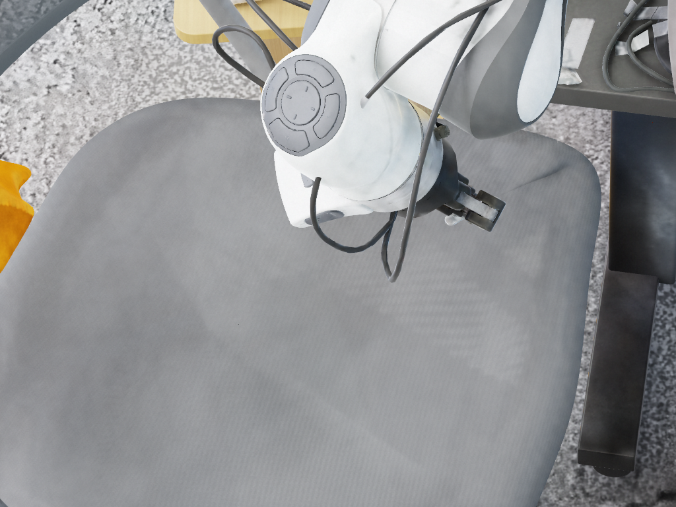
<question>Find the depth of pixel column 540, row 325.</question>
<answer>6.6 feet.</answer>
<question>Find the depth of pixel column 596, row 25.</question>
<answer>7.2 feet.</answer>
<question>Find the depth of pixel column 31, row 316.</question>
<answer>6.8 feet.</answer>
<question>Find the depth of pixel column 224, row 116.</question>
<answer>7.1 feet.</answer>
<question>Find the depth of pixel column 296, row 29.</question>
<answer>7.6 feet.</answer>
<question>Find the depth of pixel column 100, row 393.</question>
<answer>6.6 feet.</answer>
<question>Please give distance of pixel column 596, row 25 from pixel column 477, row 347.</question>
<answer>1.2 feet.</answer>
